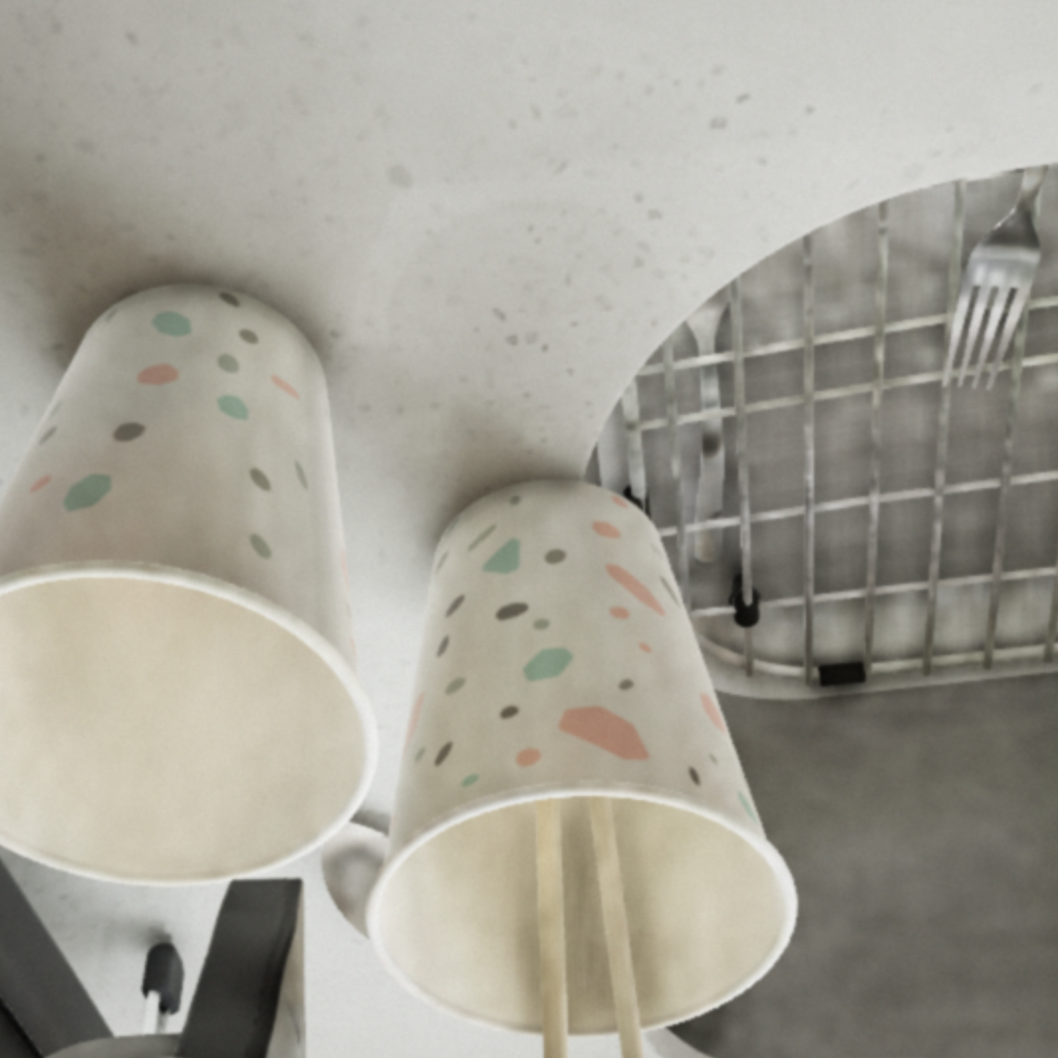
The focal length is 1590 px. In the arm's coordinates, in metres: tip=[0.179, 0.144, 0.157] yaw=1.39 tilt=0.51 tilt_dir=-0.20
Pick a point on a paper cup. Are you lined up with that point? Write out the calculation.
Paper cup: at (205, 701)
Spot straight below the gripper: (581, 66)
Gap right in the picture ≈ -0.077 m
Gap up in the picture ≈ -0.116 m
Picture right, in the arm's axes = (cos(yaw), sin(yaw)) = (cos(1.39), sin(1.39)) = (0.180, 0.984)
Picture up, in the arm's axes = (-sin(yaw), cos(yaw)) = (-0.984, 0.180)
Move = gap right × picture right + gap up × picture up = -0.077 × (0.180, 0.984) + (-0.116) × (-0.984, 0.180) = (0.100, -0.097) m
Target = tip + move = (0.179, 0.144) + (0.100, -0.097) = (0.279, 0.047) m
Distance to move = √(0.100² + (-0.097)²) = 0.139 m
Lined up (within 0.02 m)? 0.139 ≥ 0.02, so no
